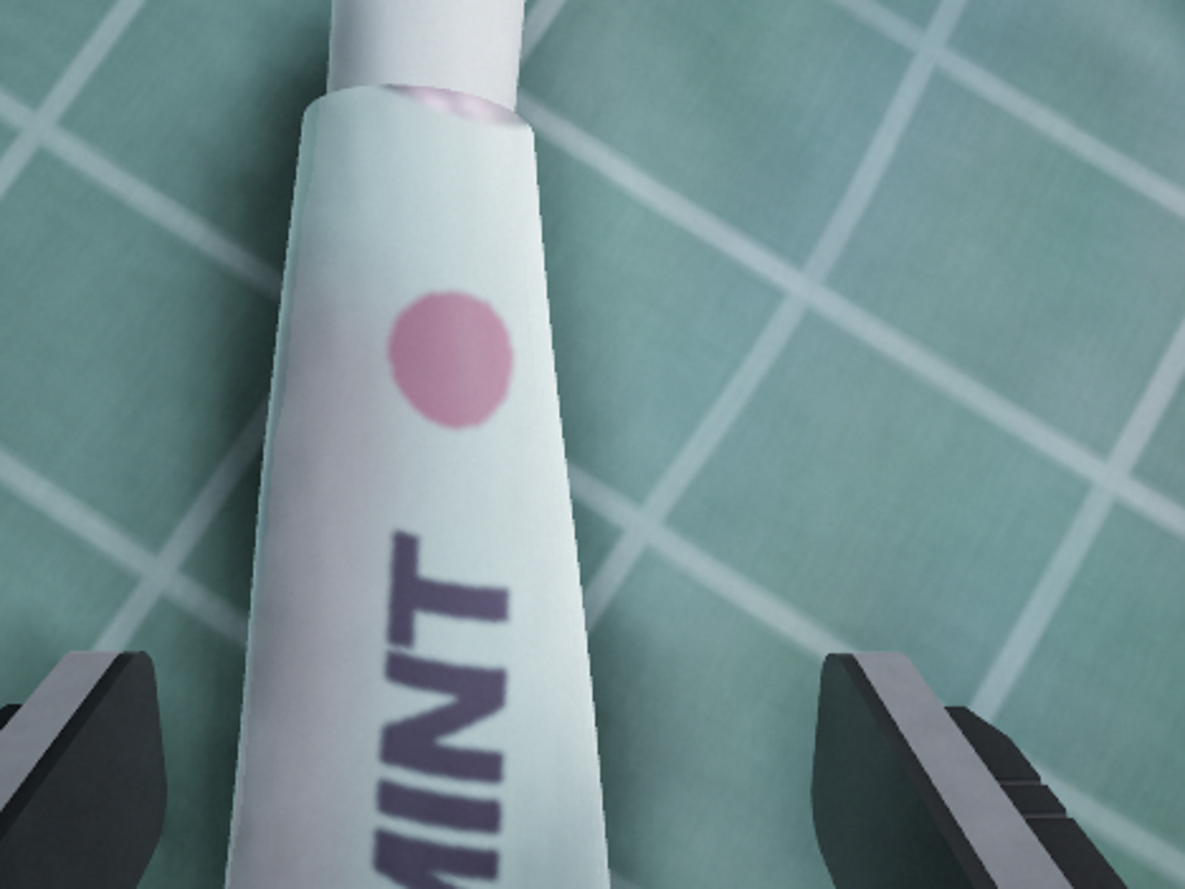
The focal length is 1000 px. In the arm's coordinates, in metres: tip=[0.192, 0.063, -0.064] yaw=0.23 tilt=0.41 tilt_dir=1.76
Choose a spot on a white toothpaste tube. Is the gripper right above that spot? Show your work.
White toothpaste tube: pixel (441, 429)
Going straight down, the gripper lands at: (488, 726)
Error right in the picture ≈ -0.004 m
Error up in the picture ≈ 0.031 m
Picture right, in the arm's axes = (cos(yaw), sin(yaw)) = (cos(0.23), sin(0.23)) = (0.974, 0.228)
Picture up, in the arm's axes = (-sin(yaw), cos(yaw)) = (-0.228, 0.974)
Move = error right · picture right + error up · picture up = -0.004 · (0.974, 0.228) + 0.031 · (-0.228, 0.974) = (-0.011, 0.029) m
Target = tip + move = (0.192, 0.063) + (-0.011, 0.029) = (0.181, 0.092) m
Distance to move = √((-0.011)² + 0.029²) = 0.031 m
Lined up (within 0.02 m)? 0.031 ≥ 0.02, so no
